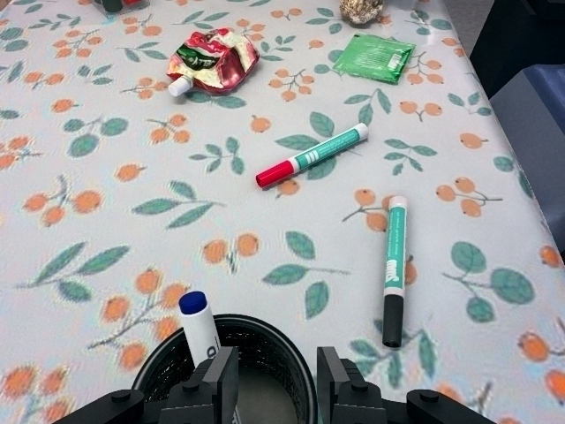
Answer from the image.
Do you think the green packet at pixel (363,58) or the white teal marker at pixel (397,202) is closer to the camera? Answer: white teal marker
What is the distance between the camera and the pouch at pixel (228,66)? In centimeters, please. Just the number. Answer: 45.4
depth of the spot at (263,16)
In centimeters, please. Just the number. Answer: 58.5
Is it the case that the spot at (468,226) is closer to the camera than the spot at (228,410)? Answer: No.
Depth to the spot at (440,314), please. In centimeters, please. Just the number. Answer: 29.7
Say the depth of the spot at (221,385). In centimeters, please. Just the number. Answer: 11.6
